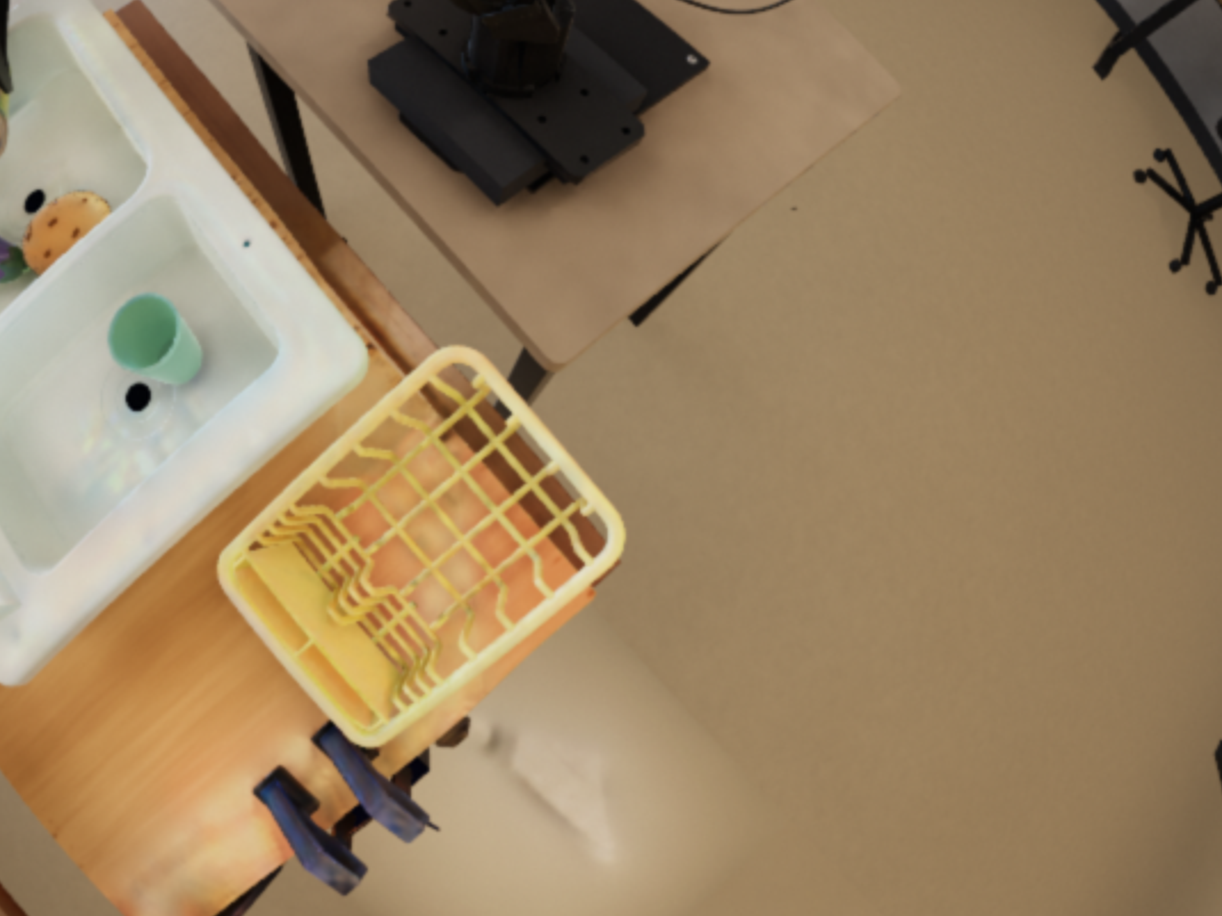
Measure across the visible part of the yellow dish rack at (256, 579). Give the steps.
Actual size: about 13.0 cm
Edge pixels: (331, 447), (505, 653)
Apparent size = sqrt((505 - 331)^2 + (653 - 447)^2) = 270 px
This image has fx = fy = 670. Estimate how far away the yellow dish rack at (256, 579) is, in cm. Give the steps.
Distance from the camera = focal length * actual size / apparent size = 670 * 13.0 / 270 = 32.3 cm
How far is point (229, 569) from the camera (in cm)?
31.8
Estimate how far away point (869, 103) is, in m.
0.514
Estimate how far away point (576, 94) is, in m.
0.408
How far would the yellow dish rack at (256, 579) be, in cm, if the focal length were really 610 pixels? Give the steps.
Distance from the camera = focal length * actual size / apparent size = 610 * 13.0 / 270 = 29.4 cm
